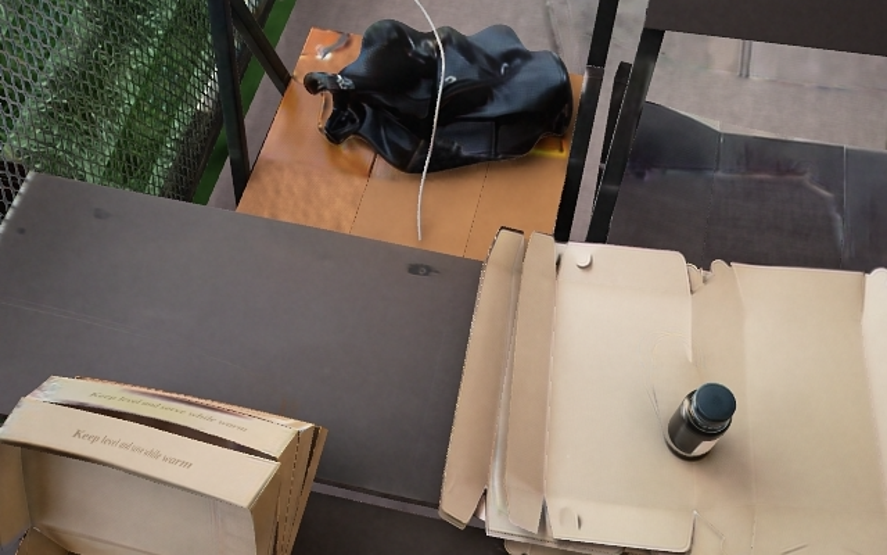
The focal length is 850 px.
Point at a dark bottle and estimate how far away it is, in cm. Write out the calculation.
Location: (685, 432)
Opposite edges: (675, 410), (716, 441)
Span in the image = √((716 − 675)² + (441 − 410)²) = 51 px
Real span ≈ 3.9 cm
Distance = focal length × real span / span in the image = 850 × 3.9 / 51 = 65.0 cm
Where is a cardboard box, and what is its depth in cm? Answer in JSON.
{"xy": [449, 518], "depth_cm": 67.3}
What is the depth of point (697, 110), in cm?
172.1
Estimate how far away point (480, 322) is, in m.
0.750
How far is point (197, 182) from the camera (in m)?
1.522
